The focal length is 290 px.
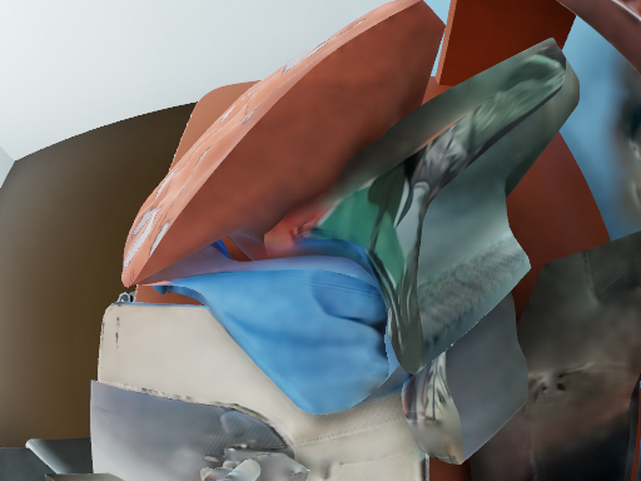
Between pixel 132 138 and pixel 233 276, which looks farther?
pixel 132 138

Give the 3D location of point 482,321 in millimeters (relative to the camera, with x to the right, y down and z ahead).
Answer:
(58, 29, 91)

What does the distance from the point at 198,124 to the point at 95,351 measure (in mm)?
1089

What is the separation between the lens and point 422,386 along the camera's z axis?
0.101 m

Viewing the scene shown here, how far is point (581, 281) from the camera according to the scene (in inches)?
4.67

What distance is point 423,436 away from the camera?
0.301 feet

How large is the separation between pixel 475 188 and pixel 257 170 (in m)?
0.070

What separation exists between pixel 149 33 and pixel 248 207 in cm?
157.7

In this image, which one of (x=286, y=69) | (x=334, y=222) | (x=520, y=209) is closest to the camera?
(x=334, y=222)

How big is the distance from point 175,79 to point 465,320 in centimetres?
172.8

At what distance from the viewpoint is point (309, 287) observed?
0.330ft

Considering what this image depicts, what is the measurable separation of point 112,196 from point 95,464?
1.461 m

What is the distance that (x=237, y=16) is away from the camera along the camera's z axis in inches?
40.30

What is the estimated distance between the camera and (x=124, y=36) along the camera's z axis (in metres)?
0.995

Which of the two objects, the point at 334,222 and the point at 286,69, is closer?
the point at 334,222

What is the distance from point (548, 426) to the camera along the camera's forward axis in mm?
114

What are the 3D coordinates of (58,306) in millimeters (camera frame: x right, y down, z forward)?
(-1204, 302, 950)

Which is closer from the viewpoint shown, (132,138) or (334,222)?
(334,222)

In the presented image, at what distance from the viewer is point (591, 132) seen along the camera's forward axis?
27.9 centimetres

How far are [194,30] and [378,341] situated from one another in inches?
60.27

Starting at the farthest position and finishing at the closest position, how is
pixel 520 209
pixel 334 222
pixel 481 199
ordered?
pixel 520 209
pixel 334 222
pixel 481 199

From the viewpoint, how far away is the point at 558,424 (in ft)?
0.365

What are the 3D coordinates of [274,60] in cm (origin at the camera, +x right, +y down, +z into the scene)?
(-22.6, -88.9, 126.1)
